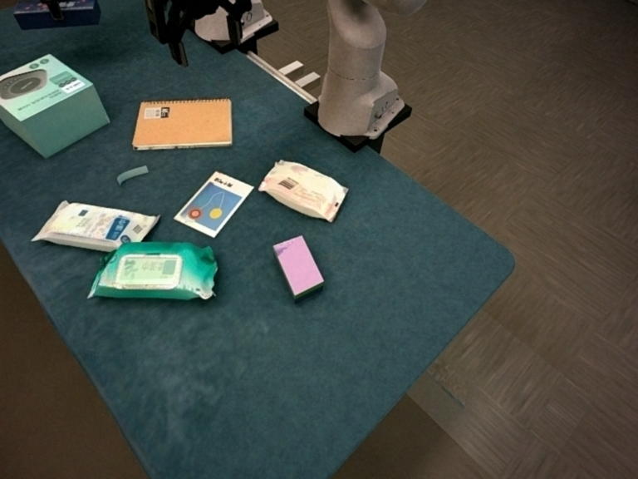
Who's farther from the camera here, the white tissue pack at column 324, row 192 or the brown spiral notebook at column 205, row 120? brown spiral notebook
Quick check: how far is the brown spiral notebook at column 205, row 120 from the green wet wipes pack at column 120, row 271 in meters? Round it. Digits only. 0.44
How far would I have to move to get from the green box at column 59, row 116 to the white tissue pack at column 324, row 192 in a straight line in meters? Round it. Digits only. 0.57
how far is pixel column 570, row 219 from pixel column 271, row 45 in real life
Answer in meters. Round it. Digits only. 1.88
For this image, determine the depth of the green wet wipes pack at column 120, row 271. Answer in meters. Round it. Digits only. 0.68
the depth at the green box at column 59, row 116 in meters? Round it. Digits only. 0.86
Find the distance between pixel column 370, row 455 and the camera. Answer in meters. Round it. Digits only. 1.26
